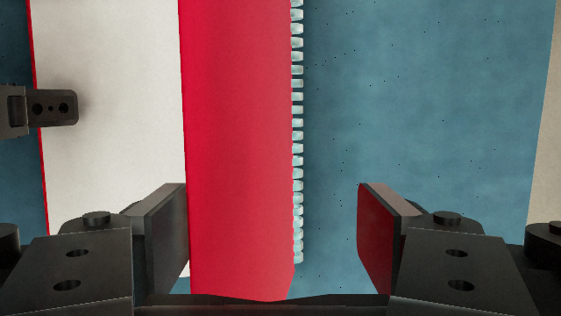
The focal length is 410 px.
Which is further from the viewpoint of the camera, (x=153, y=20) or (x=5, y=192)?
(x=5, y=192)

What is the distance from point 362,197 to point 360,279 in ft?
0.655

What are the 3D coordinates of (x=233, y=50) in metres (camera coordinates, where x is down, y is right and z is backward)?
(-0.038, -0.017, -0.146)

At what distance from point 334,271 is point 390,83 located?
5.39 inches

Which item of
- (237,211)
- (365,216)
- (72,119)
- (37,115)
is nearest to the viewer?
(365,216)

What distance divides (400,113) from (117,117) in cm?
18.7

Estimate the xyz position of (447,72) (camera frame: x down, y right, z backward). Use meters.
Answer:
(-0.057, 0.112, -0.276)

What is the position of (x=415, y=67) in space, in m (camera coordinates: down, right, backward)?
(-0.061, 0.090, -0.276)

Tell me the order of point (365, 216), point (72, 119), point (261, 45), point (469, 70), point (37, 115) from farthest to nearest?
point (469, 70), point (72, 119), point (37, 115), point (261, 45), point (365, 216)

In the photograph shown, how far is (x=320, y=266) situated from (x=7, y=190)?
0.730ft

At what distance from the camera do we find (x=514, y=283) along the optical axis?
0.135 ft

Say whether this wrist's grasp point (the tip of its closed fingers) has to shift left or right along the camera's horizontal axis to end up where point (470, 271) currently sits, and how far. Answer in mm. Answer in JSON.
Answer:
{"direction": "right", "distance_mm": 22}

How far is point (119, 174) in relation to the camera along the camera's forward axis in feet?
0.891

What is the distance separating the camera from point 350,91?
277 millimetres

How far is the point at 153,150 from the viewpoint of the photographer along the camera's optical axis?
27.0cm

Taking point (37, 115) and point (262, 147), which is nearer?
point (262, 147)

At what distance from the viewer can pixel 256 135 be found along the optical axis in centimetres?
17.8

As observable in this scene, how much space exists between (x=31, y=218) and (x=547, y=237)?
0.307 meters

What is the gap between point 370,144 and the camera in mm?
283

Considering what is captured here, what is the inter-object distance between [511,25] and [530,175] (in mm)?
103

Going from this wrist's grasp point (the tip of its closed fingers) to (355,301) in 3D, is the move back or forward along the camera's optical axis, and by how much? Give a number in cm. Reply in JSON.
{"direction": "back", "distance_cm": 6.8}

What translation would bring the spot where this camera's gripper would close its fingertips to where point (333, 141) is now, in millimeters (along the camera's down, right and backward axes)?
(-29, 38, -162)

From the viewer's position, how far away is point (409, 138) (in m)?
0.283

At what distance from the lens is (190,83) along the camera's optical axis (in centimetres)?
11.0

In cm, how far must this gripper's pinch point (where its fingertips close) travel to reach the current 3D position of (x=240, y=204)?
3.9

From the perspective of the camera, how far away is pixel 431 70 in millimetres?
276
